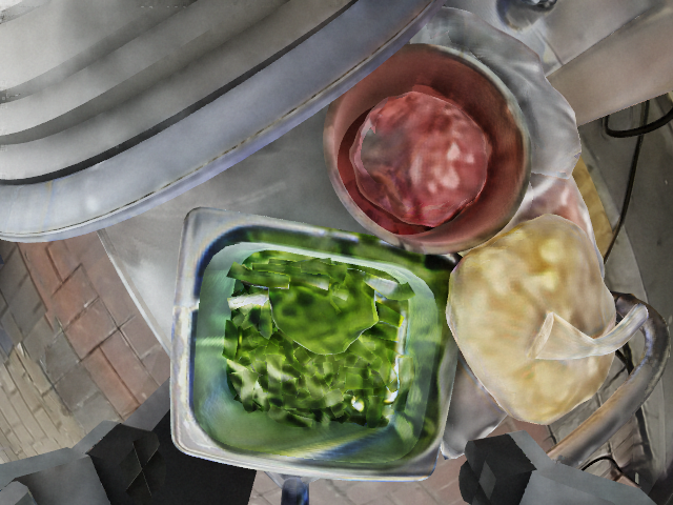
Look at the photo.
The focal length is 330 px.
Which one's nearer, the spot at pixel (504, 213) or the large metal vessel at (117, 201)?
the large metal vessel at (117, 201)

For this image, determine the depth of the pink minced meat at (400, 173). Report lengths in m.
about 0.186 m

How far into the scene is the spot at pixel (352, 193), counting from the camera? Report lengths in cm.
about 22.9 cm

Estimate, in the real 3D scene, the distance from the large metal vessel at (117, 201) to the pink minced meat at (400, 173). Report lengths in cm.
about 15.0 cm

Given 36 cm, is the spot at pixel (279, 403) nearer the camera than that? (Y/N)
Y

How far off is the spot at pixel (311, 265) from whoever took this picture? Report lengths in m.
about 0.176 m

